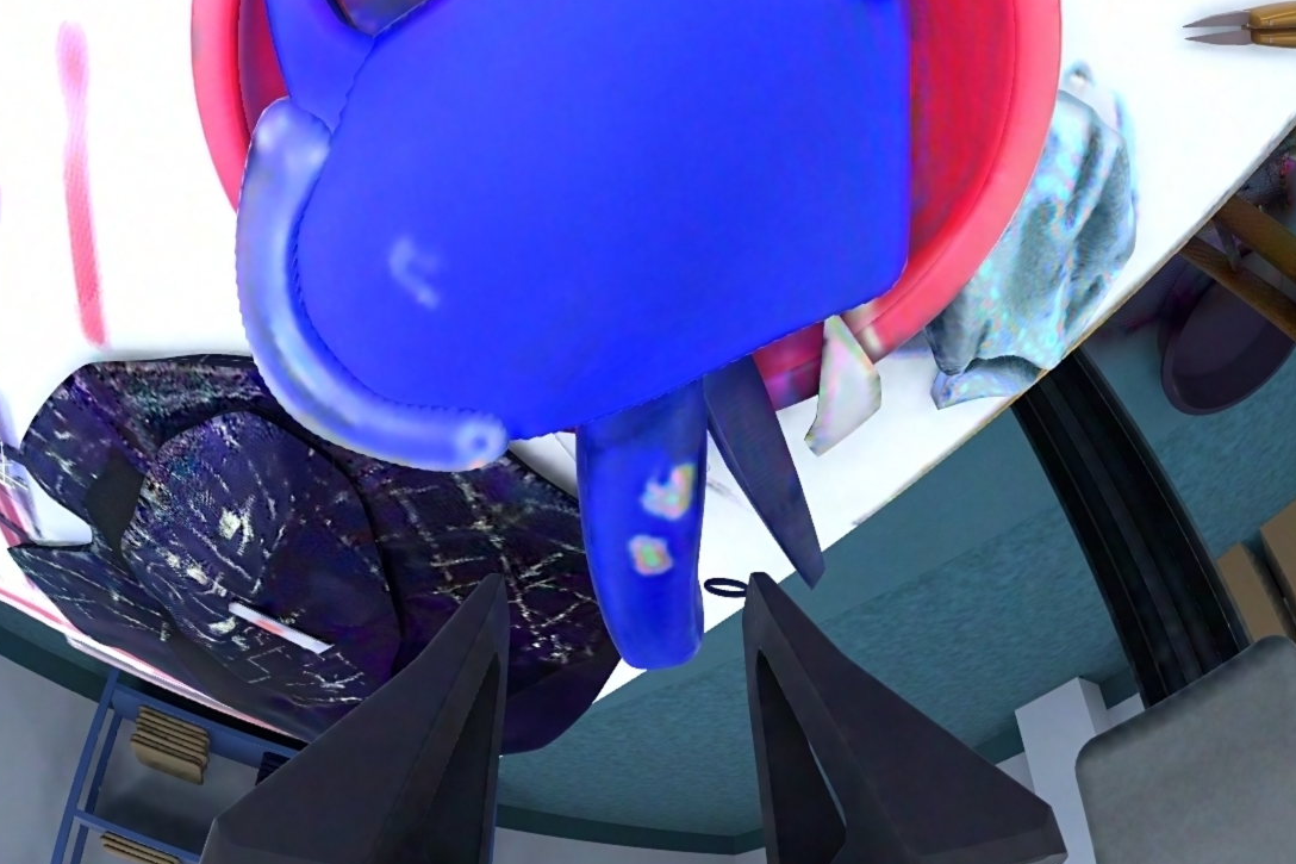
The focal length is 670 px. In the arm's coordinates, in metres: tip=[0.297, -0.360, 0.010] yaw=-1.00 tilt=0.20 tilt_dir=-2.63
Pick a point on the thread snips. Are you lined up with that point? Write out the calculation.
Thread snips: pixel (1254, 32)
Spot straight below the gripper: (626, 486)
Offset right in the image ≈ 0.196 m
Offset up in the image ≈ 0.122 m
Image right, in the arm's axes = (cos(yaw), sin(yaw)) = (cos(-1.00), sin(-1.00)) = (0.540, -0.841)
Image up, in the arm's axes = (-sin(yaw), cos(yaw)) = (0.841, 0.540)
Move = offset right × image right + offset up × image up = 0.196 × (0.540, -0.841) + 0.122 × (0.841, 0.540) = (0.208, -0.099) m
Goal = tip + move = (0.297, -0.360) + (0.208, -0.099) = (0.505, -0.459) m
Length of the move = √(0.208² + (-0.099)²) = 0.230 m
Lined up (within 0.02 m)? 0.230 ≥ 0.02, so no
